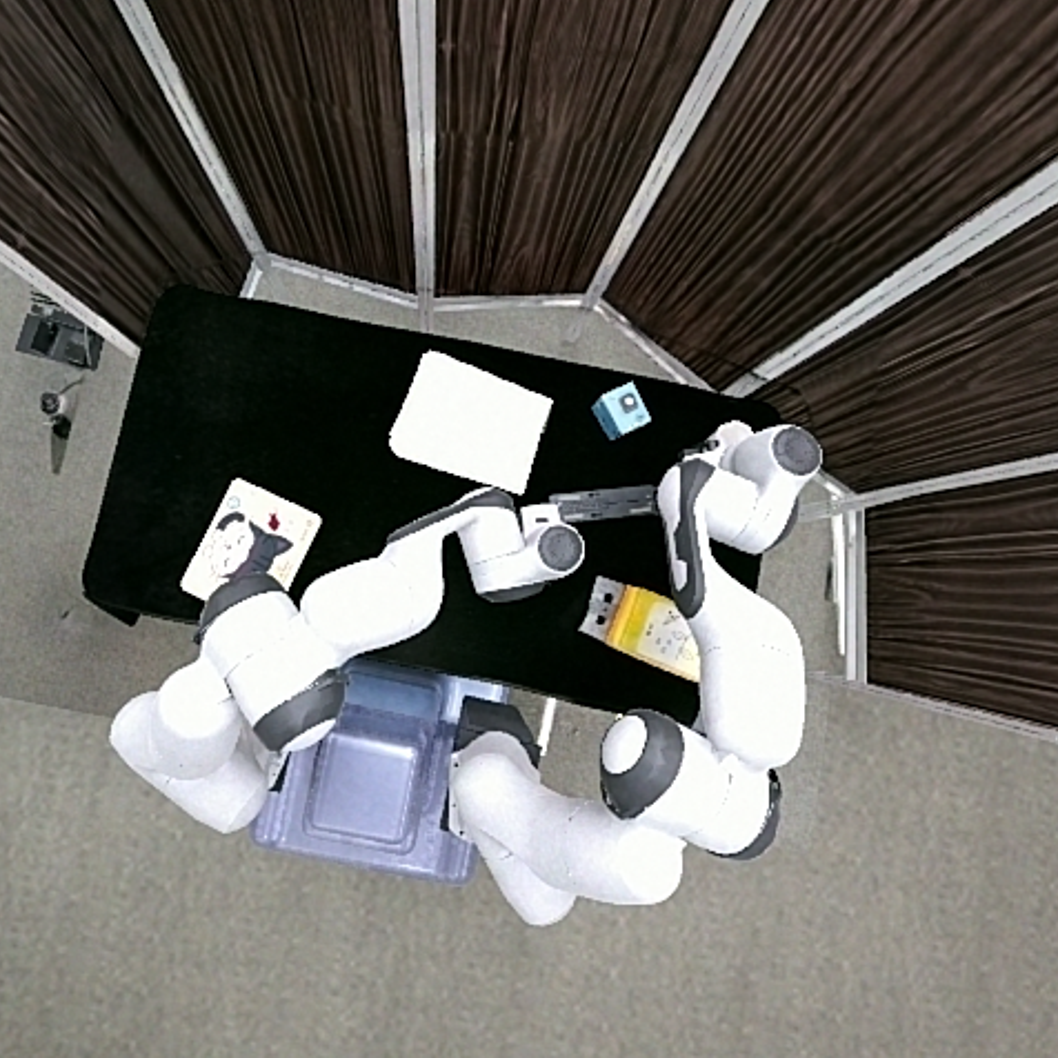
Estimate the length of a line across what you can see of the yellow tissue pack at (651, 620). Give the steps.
True size ≈ 13.0 cm
Endpoints: (636, 657), (661, 596)
Size in the image = √((661 − 636)² + (657 − 596)²) = 66 px
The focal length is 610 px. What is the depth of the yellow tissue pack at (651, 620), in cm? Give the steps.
Depth = focal length × true size ÷ size in the image = 610 × 13.0 ÷ 66 = 120.2 cm
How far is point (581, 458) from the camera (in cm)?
130.9
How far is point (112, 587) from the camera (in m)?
1.279
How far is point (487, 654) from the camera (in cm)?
127.0
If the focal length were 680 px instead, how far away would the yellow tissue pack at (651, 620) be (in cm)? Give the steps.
Depth = focal length × true size ÷ size in the image = 680 × 13.0 ÷ 66 = 133.9 cm
